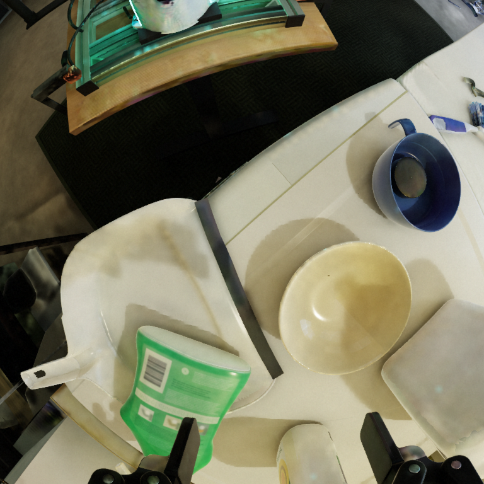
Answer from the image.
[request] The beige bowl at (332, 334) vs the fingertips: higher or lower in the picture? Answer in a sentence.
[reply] In the picture, the beige bowl at (332, 334) appears higher than the fingertips.
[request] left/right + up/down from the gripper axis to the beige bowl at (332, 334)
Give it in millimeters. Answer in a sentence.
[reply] The gripper should go 69 mm to the right and 27 mm down.
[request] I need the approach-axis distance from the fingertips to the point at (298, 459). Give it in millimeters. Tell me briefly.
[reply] About 94 mm.
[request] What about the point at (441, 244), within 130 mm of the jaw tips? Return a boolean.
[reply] false
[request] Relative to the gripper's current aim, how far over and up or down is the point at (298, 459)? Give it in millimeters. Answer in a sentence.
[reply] Move the gripper 32 mm to the right and 184 mm down.
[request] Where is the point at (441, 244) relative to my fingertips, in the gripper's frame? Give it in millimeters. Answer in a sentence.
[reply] You'd move 229 mm to the right, 76 mm up and 175 mm forward.
